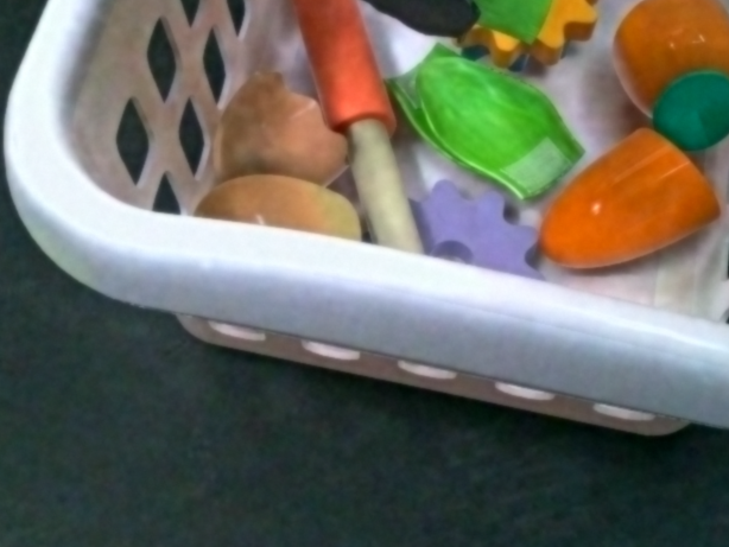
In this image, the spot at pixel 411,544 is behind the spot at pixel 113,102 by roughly 2.0 in.
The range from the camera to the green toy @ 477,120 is 15.2 in.
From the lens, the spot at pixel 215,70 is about 15.9 in away.
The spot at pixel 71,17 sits 10.6 in from the camera.
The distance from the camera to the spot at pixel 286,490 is 13.5 in.
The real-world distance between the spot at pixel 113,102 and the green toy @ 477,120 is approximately 5.3 in.
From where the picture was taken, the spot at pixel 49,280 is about 14.5 in away.
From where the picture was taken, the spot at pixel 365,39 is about 14.9 in away.
